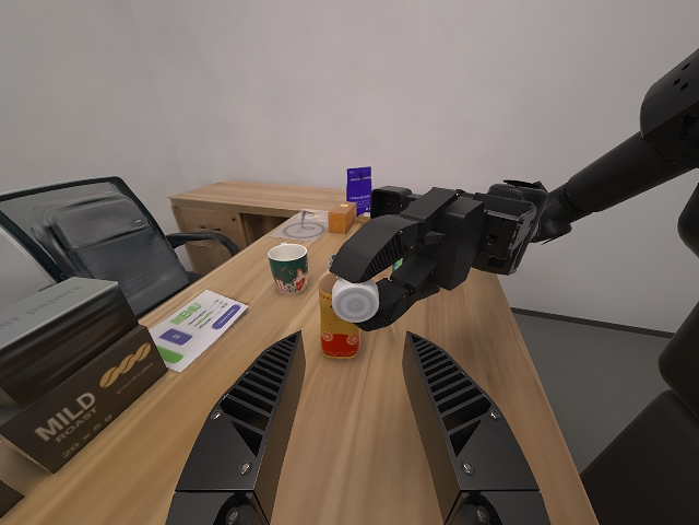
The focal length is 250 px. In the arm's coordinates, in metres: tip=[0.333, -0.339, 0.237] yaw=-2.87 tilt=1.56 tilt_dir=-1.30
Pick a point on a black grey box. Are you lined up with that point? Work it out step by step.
Black grey box: at (30, 361)
Where the gripper would land if lowered vertically: (351, 521)
Offset right in the image ≈ -0.338 m
Offset up in the image ≈ 0.082 m
Image right, in the arm's axes = (cos(yaw), sin(yaw)) = (cos(-2.87), sin(-2.87)) = (-0.963, -0.268)
Image up, in the arm's axes = (-sin(yaw), cos(yaw)) = (0.268, -0.963)
Move = offset right × image right + offset up × image up = -0.338 × (-0.963, -0.268) + 0.082 × (0.268, -0.963) = (0.347, 0.012) m
New position = tip + move = (0.333, -0.339) + (0.347, 0.012) = (0.680, -0.327) m
Length of the move = √(0.347² + 0.012²) = 0.347 m
Lined up (within 0.02 m)? 0.347 ≥ 0.02, so no
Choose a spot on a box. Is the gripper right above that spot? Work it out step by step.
Box: at (91, 407)
Where the gripper would land if lowered vertically: (351, 521)
Offset right in the image ≈ -0.334 m
Offset up in the image ≈ 0.092 m
Image right, in the arm's axes = (cos(yaw), sin(yaw)) = (cos(-2.87), sin(-2.87)) = (-0.963, -0.268)
Image up, in the arm's axes = (-sin(yaw), cos(yaw)) = (0.268, -0.963)
Move = offset right × image right + offset up × image up = -0.334 × (-0.963, -0.268) + 0.092 × (0.268, -0.963) = (0.346, 0.001) m
New position = tip + move = (0.333, -0.339) + (0.346, 0.001) = (0.679, -0.338) m
Length of the move = √(0.346² + 0.001²) = 0.346 m
Lined up (within 0.02 m)? 0.346 ≥ 0.02, so no
